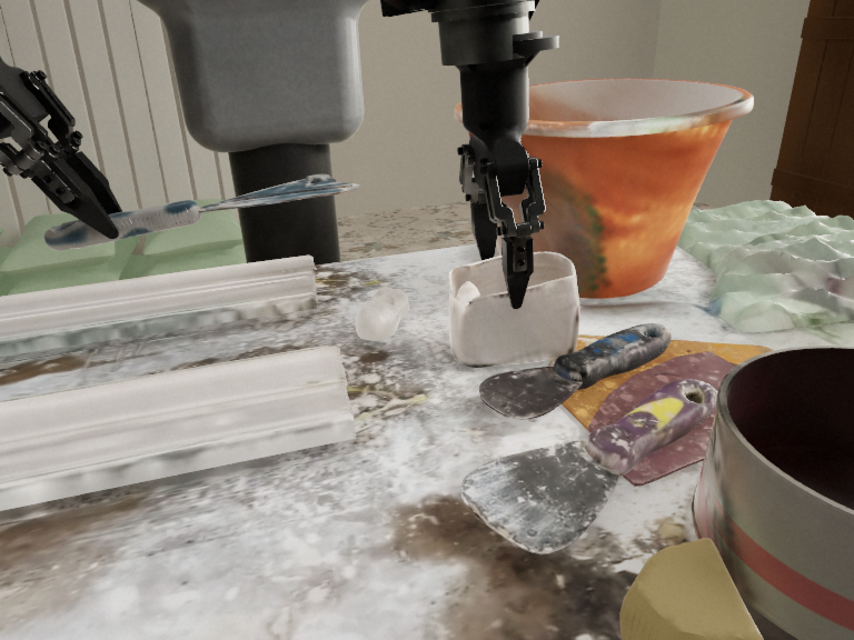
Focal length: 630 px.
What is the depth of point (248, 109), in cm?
71.4
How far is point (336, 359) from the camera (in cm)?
47.2
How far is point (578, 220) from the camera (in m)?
0.586
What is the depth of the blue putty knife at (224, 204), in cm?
43.8
